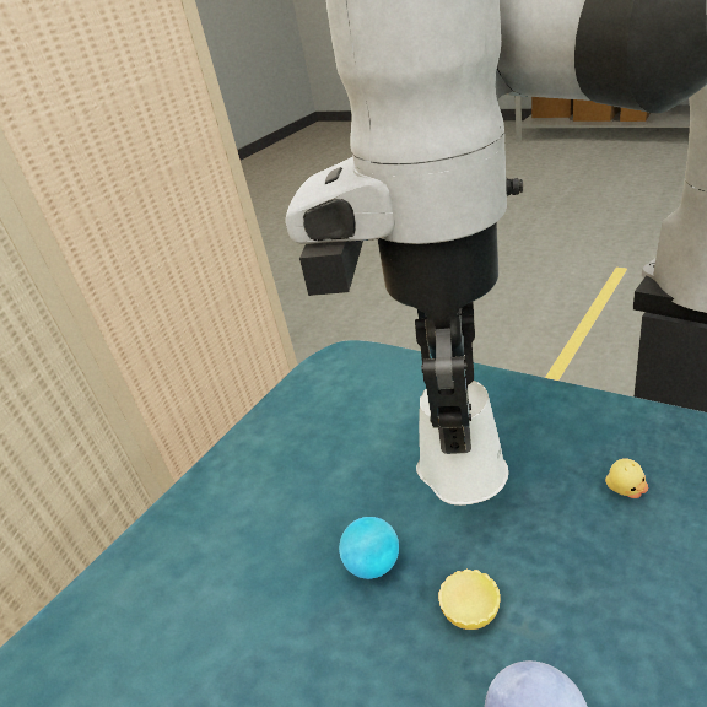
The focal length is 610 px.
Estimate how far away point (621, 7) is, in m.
0.276
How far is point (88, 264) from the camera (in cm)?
107.0
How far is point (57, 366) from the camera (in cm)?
103.0
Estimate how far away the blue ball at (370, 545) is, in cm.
48.0
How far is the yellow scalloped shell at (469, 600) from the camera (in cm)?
48.8
